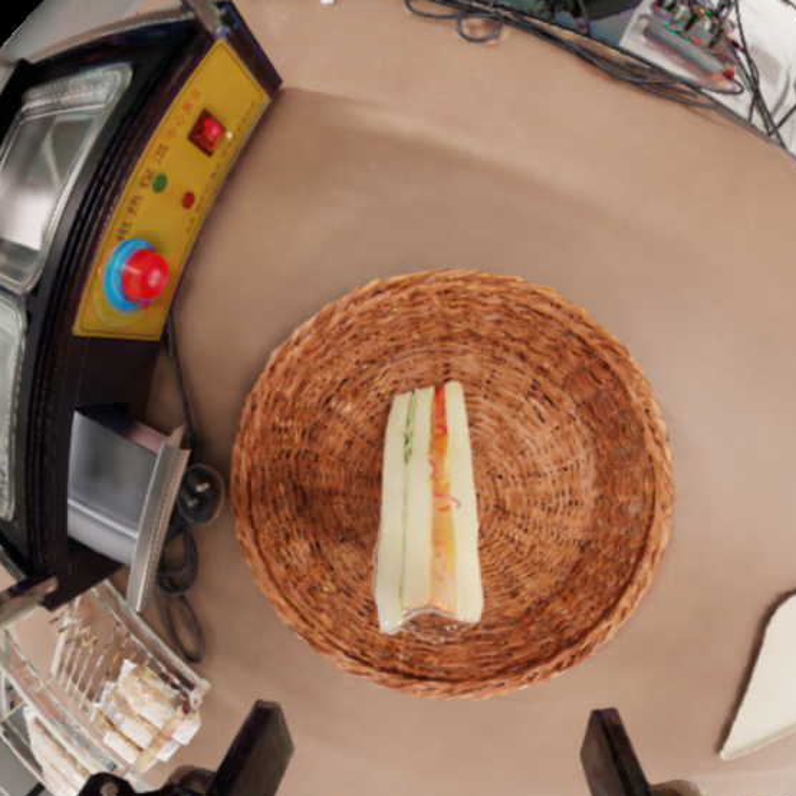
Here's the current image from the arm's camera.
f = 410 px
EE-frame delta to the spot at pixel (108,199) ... left: 0.210 m, up: 0.220 m, forward: 0.079 m
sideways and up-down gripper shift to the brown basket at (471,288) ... right: 0.014 m, up: 0.152 m
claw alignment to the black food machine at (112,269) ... left: 0.221 m, up: 0.180 m
